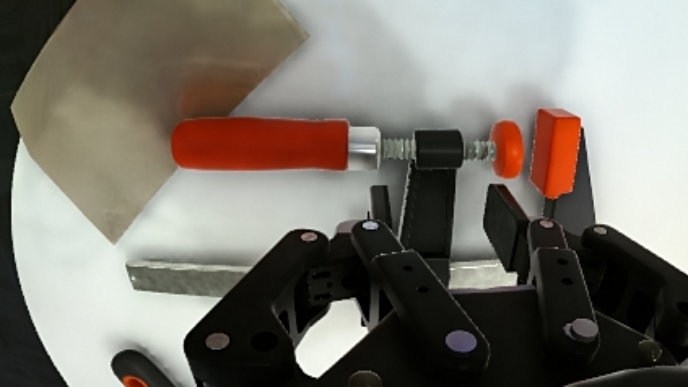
Is the gripper lined up with the surface at column 470, row 117 to within 5 centimetres? (yes/no)

Yes

To center the gripper on the tan rectangular sheet at pixel column 168, row 25, go left or right?

Confirmed: left.

Up-down offset from the TCP line to the tan rectangular sheet at pixel column 168, row 25, per the wrist camera? No need to be exact.

Shift 8 centimetres up to line up.

How deep is the surface at column 470, row 117 relative to the fingertips, in the gripper's pointing direction? No need to be exact.

Still 2 centimetres.

State whether the surface at column 56, row 163 appears left or right of the gripper.

I'm going with left.

To aim at the surface at column 56, row 163, must I shift up or down in what my camera sees?

Up, toward the surface at column 56, row 163.

